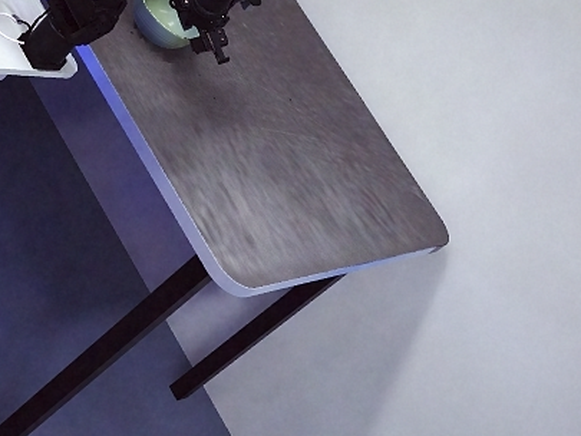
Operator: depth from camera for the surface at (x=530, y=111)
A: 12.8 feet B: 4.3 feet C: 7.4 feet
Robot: C
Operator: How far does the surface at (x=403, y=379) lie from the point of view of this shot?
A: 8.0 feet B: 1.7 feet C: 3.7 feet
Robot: A
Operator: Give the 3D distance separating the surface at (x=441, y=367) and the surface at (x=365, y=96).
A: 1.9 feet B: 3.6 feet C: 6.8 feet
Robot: A
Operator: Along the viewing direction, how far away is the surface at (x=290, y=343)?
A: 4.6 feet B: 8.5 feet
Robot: B
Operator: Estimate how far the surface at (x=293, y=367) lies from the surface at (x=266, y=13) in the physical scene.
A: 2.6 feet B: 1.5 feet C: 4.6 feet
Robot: A
